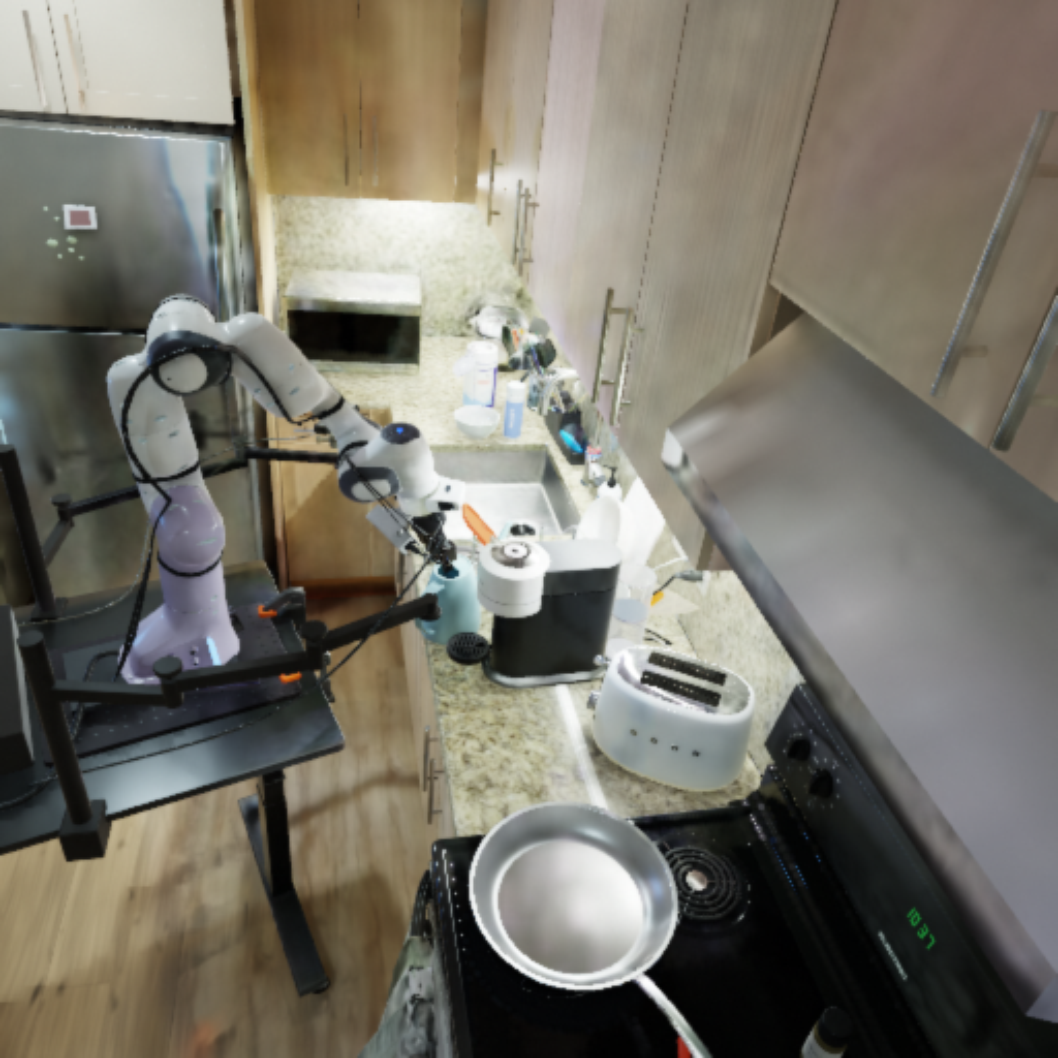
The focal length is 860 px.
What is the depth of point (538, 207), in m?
2.048
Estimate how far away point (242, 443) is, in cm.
211.7
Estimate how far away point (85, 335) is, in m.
2.374
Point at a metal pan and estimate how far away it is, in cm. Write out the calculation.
Location: (608, 916)
Endpoints: (576, 989), (650, 839)
Apparent size = √((650 - 576)² + (989 - 839)²) = 167 px
Real size ≈ 26.2 cm
Distance = focal length · real size / apparent size = 860 · 26.2 / 167 = 134.9 cm
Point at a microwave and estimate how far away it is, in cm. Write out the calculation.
Location: (375, 306)
Endpoints: (283, 318), (421, 326)
Apparent size = √((421 - 283)² + (326 - 318)²) = 138 px
Real size ≈ 46.2 cm
Distance = focal length · real size / apparent size = 860 · 46.2 / 138 = 287.9 cm
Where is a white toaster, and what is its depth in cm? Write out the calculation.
Location: (656, 701)
Endpoints: (589, 698), (749, 738)
Apparent size = √((749 - 589)² + (738 - 698)²) = 165 px
Real size ≈ 31.4 cm
Distance = focal length · real size / apparent size = 860 · 31.4 / 165 = 163.7 cm
